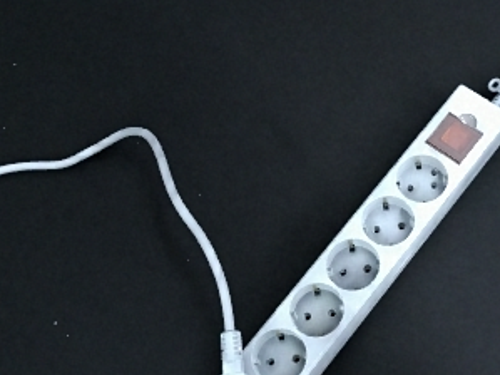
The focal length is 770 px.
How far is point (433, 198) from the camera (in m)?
0.590
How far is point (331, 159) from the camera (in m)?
0.637
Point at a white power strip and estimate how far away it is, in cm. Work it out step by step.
Position in the image: (281, 344)
Endpoints: (333, 240), (389, 285)
Apparent size = √((389 - 333)² + (285 - 240)²) = 72 px
Physical size ≈ 5.4 cm
Distance = focal length × physical size / apparent size = 770 × 5.4 / 72 = 57.8 cm
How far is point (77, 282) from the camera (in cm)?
62.1
